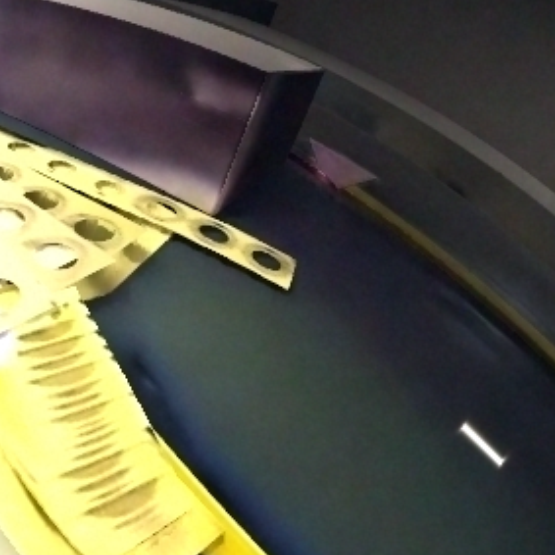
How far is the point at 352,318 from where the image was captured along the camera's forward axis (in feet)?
1.105

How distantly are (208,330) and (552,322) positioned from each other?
487mm

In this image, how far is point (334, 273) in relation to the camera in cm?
37.9

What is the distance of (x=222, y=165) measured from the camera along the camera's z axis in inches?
13.55

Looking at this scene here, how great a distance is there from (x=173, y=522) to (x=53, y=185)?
0.233 metres

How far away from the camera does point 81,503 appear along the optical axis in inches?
5.36

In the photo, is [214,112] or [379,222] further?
[379,222]

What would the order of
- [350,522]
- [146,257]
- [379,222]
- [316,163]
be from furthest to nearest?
1. [316,163]
2. [379,222]
3. [146,257]
4. [350,522]

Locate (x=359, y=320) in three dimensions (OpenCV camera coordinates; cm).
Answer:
(6.2, 3.1, 33.9)

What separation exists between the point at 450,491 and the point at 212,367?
15.9 cm

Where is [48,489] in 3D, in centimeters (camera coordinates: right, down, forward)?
(-7.8, 7.4, 13.4)

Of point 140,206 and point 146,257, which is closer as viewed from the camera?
point 146,257

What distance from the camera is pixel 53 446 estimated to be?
5.83 inches

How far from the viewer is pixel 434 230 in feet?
1.902

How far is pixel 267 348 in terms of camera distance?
0.890 ft

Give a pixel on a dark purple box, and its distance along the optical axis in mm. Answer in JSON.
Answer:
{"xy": [224, 130], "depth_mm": 331}

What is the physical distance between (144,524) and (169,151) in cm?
28.6

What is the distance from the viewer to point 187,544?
14.6 cm
